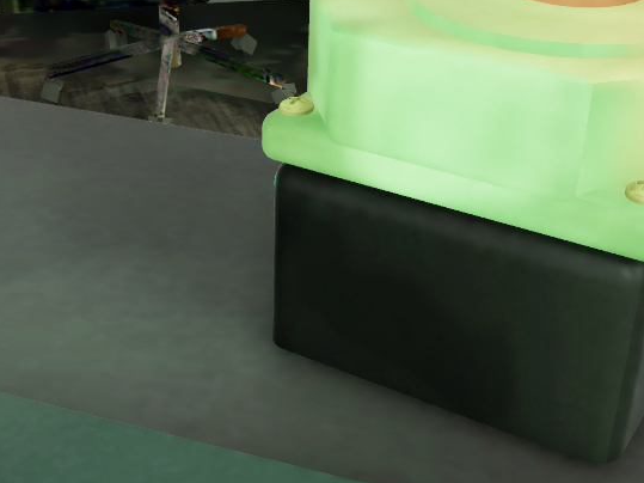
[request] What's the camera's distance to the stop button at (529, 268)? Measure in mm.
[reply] Approximately 167 millimetres.
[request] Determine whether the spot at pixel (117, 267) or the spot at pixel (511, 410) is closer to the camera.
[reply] The spot at pixel (511, 410).
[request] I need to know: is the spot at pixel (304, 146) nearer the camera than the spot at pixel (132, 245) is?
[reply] Yes.
